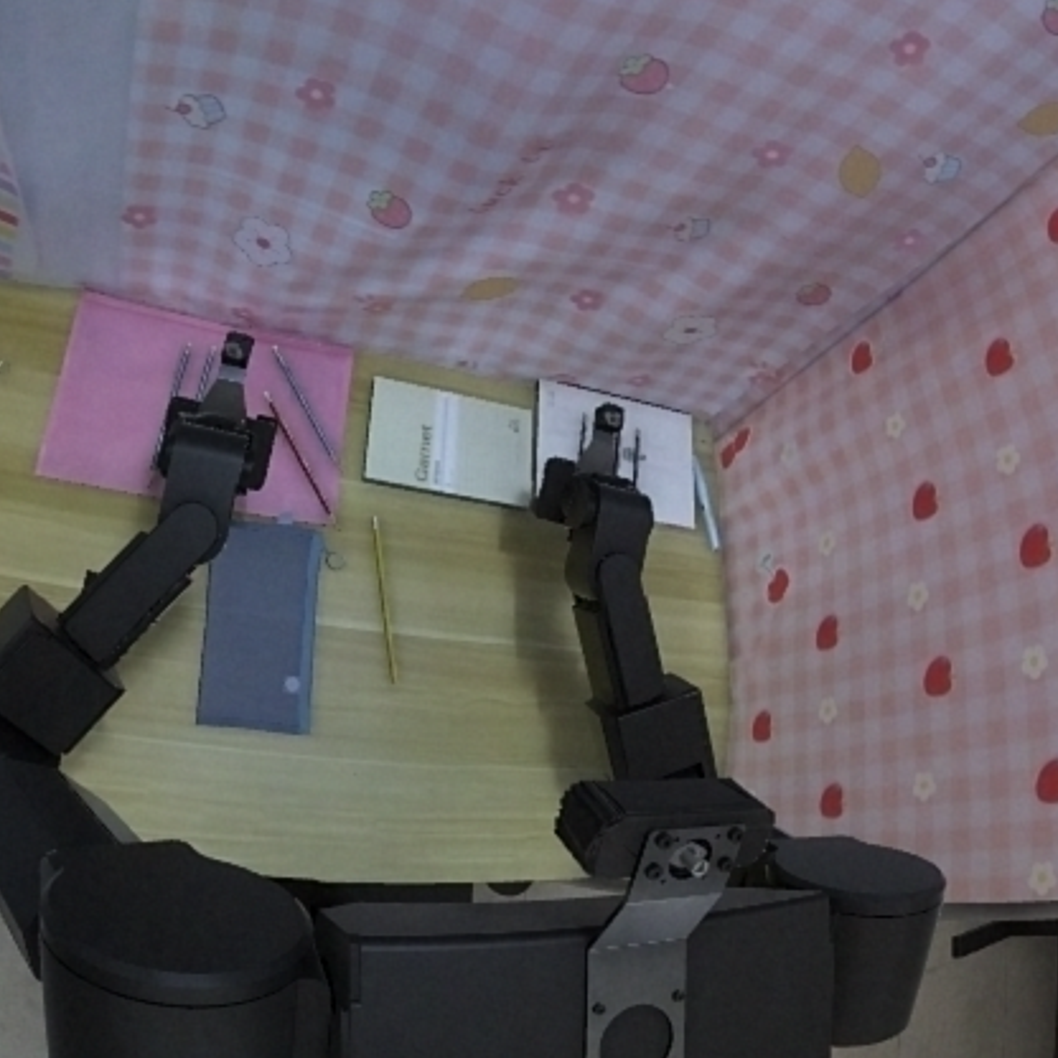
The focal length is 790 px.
What's the as-the-crow-flies distance from the cream notebook @ 443,443 to the pink document folder @ 125,357?
0.394m

how big is the cream notebook @ 443,443 lengthwise
0.210m

distance from camera to the pink document folder @ 125,357?
0.831m

What's the depth of the cream notebook @ 443,443 in this frame?
0.944m

